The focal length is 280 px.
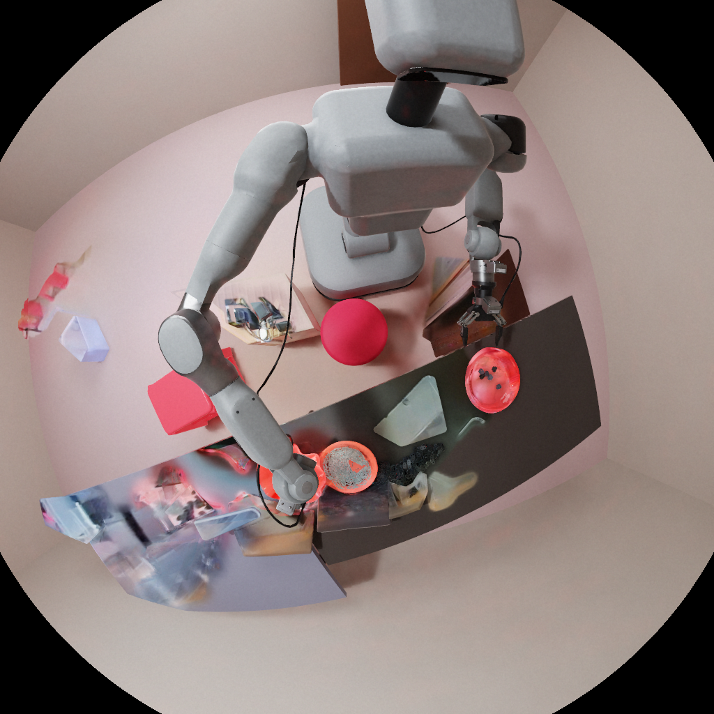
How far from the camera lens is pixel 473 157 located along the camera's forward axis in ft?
1.12

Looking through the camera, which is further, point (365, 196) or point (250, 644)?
point (250, 644)

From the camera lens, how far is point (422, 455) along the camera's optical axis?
0.89 meters

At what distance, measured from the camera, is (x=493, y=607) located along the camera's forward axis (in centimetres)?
81.6

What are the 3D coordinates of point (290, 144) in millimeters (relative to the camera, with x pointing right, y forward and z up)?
(-99, 326, 316)

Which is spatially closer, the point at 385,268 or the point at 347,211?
the point at 347,211

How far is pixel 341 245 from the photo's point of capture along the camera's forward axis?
4.006 ft

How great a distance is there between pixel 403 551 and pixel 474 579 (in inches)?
20.17

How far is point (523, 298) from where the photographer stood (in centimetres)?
148.2

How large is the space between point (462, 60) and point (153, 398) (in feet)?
4.89

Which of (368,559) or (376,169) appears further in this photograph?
(368,559)

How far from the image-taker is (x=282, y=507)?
0.56 meters

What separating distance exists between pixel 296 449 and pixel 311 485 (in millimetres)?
372

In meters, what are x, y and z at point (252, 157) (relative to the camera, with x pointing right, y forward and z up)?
(-0.156, 0.326, 0.299)

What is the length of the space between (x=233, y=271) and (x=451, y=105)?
0.47 meters

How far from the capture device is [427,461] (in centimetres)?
88.8

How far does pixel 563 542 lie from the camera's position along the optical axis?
1.03 metres
